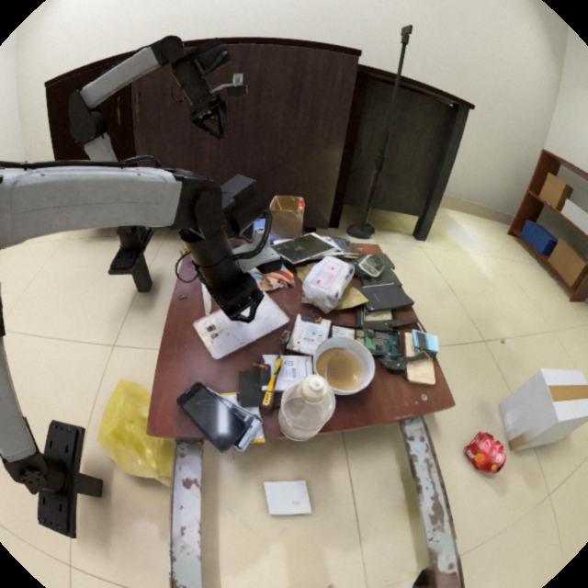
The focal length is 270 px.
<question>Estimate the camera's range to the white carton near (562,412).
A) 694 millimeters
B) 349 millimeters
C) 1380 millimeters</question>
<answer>B</answer>
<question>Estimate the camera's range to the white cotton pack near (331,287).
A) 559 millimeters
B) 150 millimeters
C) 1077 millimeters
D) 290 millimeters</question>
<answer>A</answer>
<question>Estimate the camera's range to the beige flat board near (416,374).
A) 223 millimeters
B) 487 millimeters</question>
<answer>B</answer>
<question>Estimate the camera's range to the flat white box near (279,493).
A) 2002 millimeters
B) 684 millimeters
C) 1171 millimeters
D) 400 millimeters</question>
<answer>D</answer>
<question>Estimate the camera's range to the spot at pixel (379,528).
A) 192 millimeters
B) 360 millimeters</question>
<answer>B</answer>
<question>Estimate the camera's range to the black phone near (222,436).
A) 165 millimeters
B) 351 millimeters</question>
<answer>B</answer>
